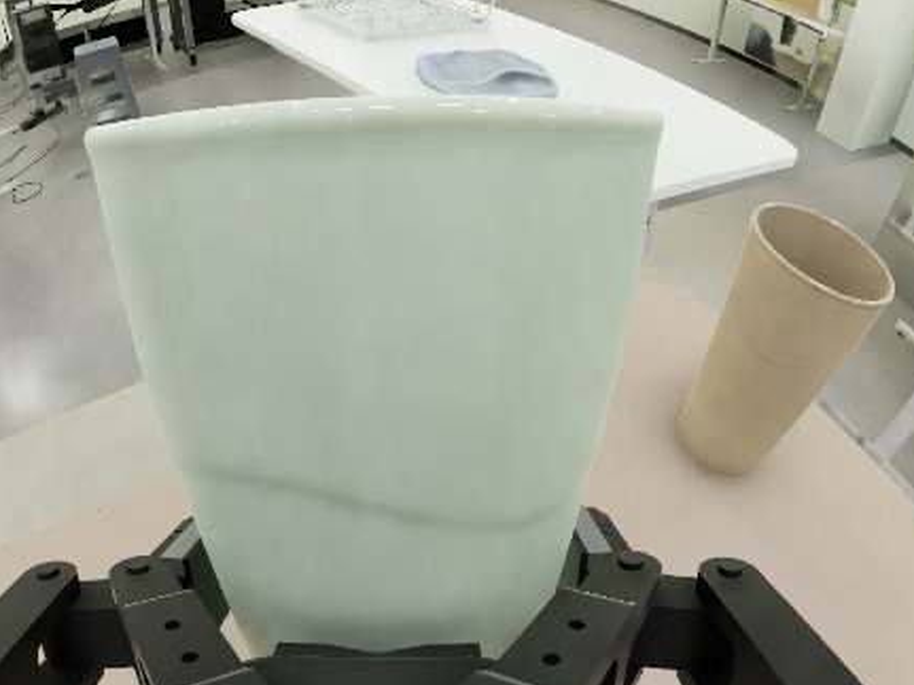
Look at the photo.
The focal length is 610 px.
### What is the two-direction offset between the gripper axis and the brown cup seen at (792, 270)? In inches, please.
Right 7.1in / up 2.8in.

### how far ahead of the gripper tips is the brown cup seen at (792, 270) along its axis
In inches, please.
4.3in.

